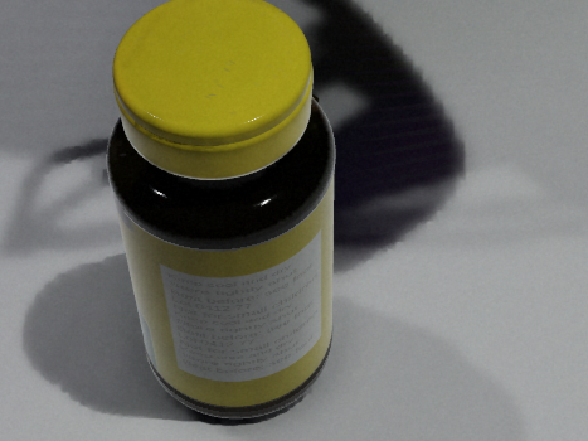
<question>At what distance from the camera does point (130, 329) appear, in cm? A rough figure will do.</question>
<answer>approximately 33 centimetres</answer>
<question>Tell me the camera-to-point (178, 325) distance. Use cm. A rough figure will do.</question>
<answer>approximately 28 centimetres</answer>
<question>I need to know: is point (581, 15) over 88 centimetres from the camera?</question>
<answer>no</answer>
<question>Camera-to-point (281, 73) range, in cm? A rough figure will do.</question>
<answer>approximately 24 centimetres</answer>
